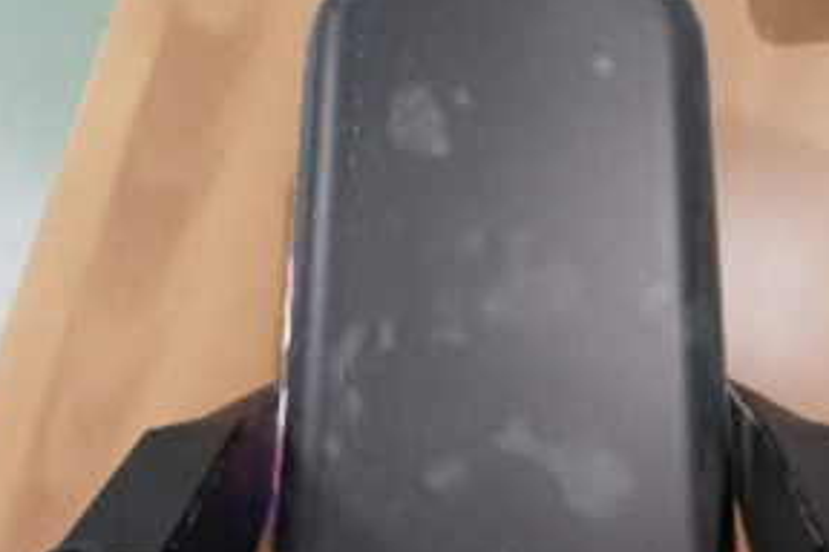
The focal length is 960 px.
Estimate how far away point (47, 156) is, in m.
0.963
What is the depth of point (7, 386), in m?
0.174
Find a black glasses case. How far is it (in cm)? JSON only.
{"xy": [551, 369], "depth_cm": 12.7}
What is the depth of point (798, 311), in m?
0.178
